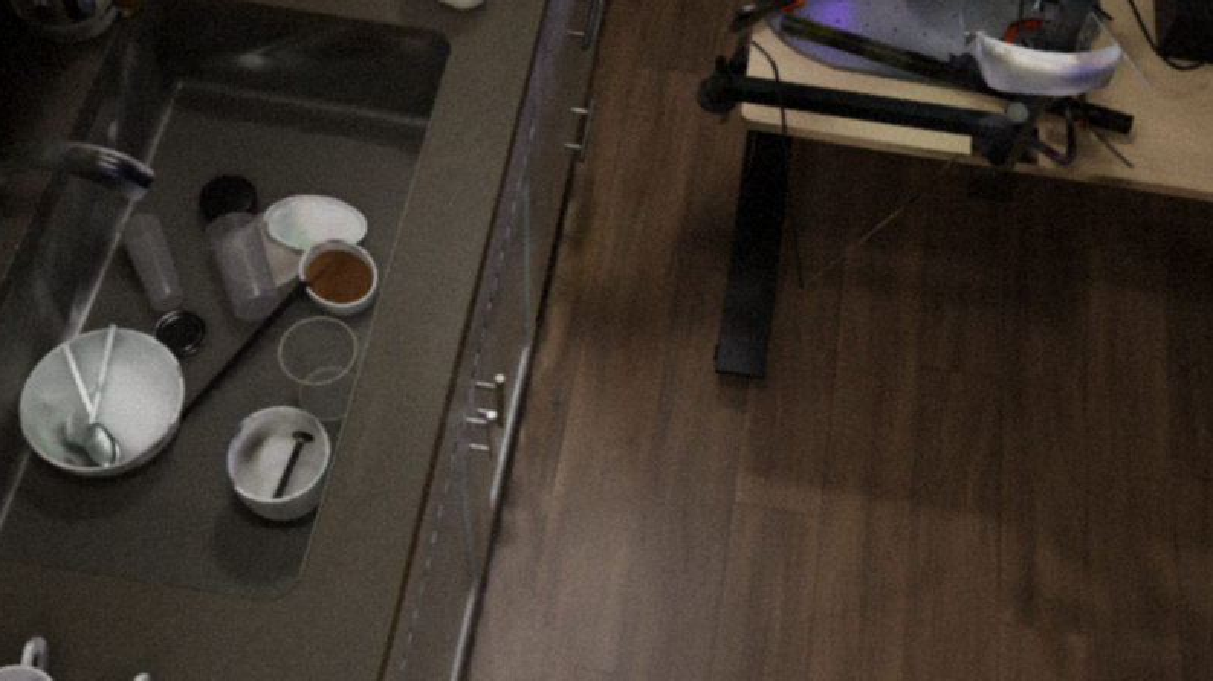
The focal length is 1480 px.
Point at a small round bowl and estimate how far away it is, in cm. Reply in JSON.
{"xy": [352, 287], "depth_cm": 179.8}
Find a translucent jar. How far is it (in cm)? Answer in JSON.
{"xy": [251, 292], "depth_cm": 174.5}
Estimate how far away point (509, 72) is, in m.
1.777
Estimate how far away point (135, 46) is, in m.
1.814
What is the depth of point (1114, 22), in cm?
207.5
